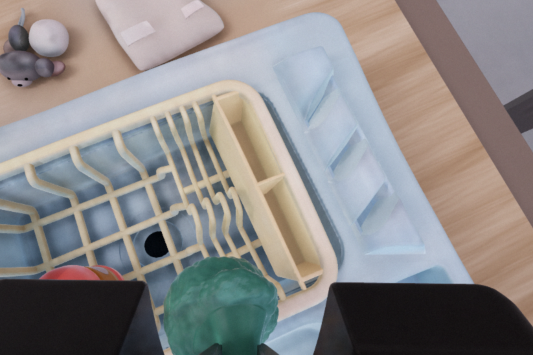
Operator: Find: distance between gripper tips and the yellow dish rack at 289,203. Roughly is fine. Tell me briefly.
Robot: roughly 0.11 meters
